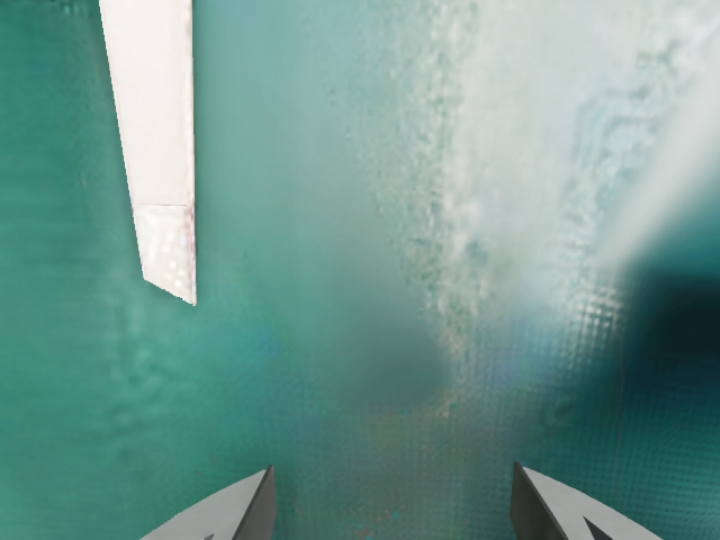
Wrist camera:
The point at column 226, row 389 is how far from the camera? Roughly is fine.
16 centimetres.

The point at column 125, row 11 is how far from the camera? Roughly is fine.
13 centimetres.

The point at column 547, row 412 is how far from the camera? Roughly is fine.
17 centimetres.

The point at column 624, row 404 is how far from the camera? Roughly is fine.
17 centimetres.

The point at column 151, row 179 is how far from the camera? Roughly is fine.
14 centimetres.

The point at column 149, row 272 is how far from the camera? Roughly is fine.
15 centimetres.

